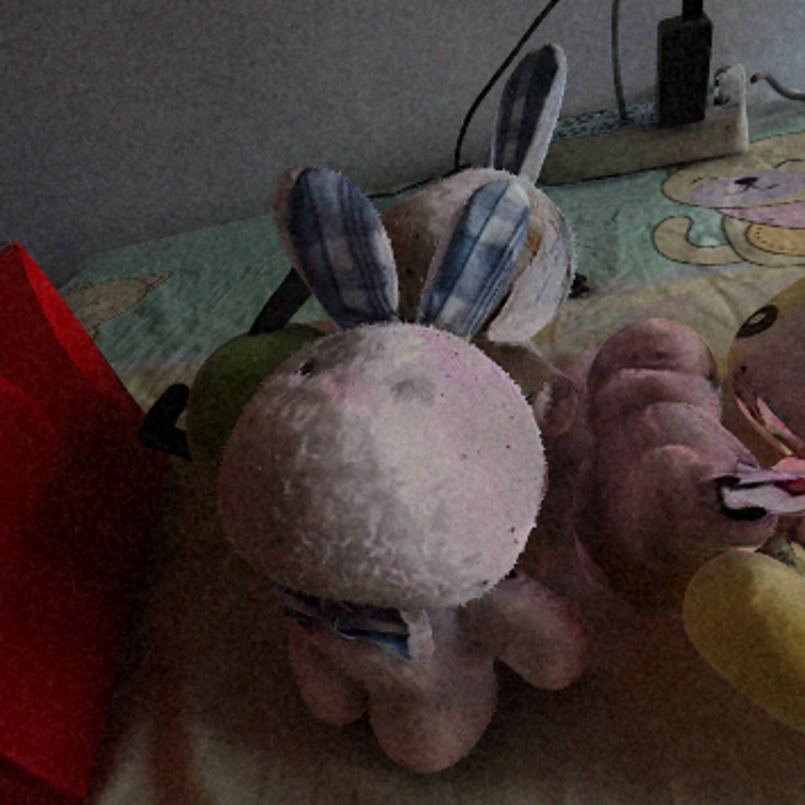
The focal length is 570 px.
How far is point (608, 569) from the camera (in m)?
0.150
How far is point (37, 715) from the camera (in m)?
0.169
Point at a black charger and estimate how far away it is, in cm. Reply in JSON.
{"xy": [674, 87], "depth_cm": 40.1}
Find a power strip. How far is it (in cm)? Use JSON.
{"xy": [571, 148], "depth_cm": 45.9}
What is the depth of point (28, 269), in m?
0.238
